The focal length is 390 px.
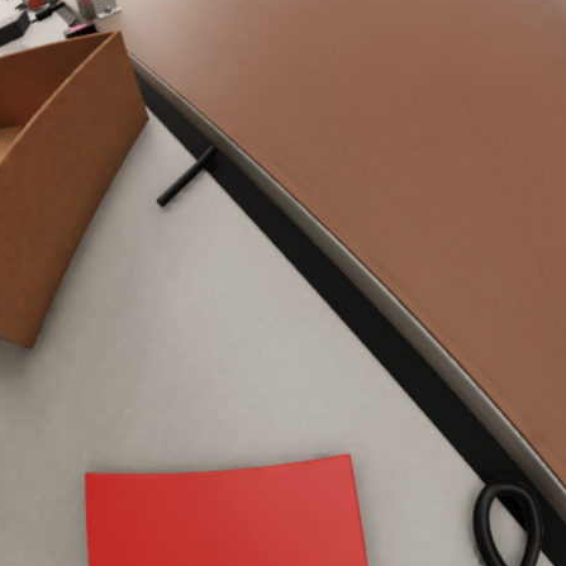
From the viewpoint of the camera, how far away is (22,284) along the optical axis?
142 millimetres

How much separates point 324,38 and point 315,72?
61mm

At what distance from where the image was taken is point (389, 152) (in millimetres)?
189

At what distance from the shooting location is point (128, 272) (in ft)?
0.567

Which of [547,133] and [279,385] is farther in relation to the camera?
[547,133]

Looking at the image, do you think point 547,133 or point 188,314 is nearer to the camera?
point 188,314

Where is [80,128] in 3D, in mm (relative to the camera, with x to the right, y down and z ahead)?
(-102, -77, 164)

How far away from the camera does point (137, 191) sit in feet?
0.657

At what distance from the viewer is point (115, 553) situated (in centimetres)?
10.7

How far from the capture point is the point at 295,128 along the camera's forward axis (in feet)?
0.661

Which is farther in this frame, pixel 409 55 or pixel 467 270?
pixel 409 55

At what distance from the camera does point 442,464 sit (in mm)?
125

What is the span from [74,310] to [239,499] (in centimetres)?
11.3

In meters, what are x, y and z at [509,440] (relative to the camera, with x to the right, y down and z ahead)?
(0.088, 0.062, 0.124)

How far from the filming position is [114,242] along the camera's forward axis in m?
0.183

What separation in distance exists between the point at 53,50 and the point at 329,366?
247mm

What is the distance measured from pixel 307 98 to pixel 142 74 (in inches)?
6.24

